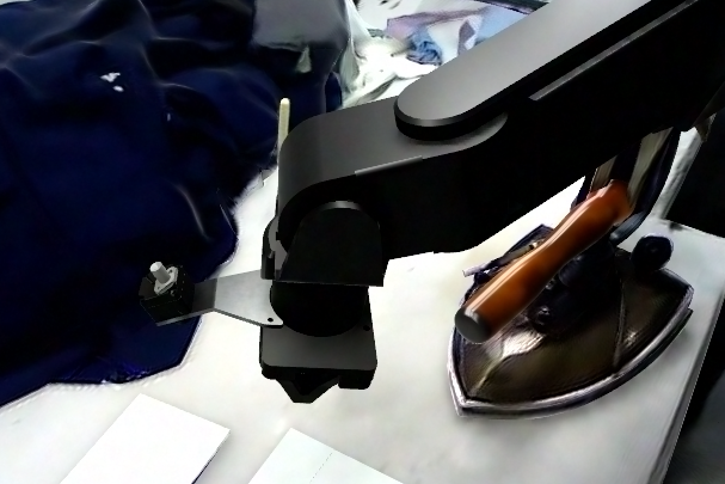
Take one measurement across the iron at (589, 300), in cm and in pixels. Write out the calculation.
Physical size: about 15.8 cm
Opposite edges: (534, 228), (642, 371)
Apparent size = sqrt((642 - 534)^2 + (371 - 228)^2) = 179 px
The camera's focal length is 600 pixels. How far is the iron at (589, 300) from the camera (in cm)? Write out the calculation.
Depth = focal length * physical size / apparent size = 600 * 15.8 / 179 = 53.0 cm
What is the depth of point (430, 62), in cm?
97.5
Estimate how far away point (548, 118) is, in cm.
27.0
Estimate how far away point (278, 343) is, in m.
0.345
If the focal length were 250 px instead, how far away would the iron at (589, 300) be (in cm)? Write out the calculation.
Depth = focal length * physical size / apparent size = 250 * 15.8 / 179 = 22.1 cm
